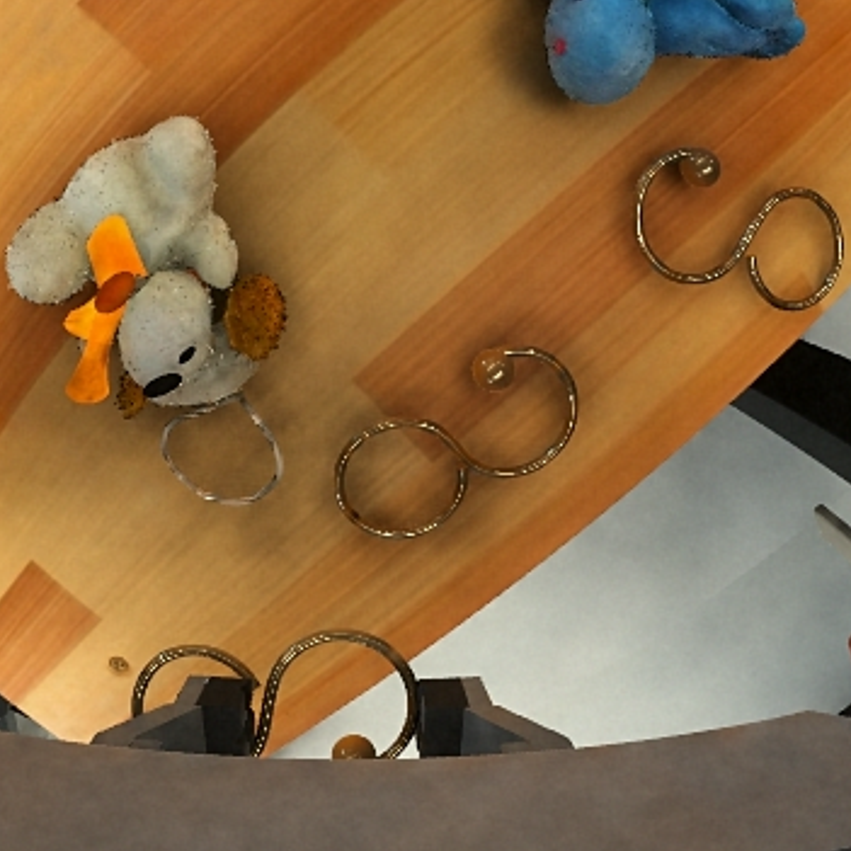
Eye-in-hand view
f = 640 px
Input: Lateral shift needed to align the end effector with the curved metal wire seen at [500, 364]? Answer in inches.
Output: right by 1.5 inches
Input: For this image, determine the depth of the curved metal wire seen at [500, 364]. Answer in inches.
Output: roughly 5.7 inches
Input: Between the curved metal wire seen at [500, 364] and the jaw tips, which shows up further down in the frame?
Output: the jaw tips
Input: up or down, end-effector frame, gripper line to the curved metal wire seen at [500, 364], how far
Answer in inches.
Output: up by 3.1 inches
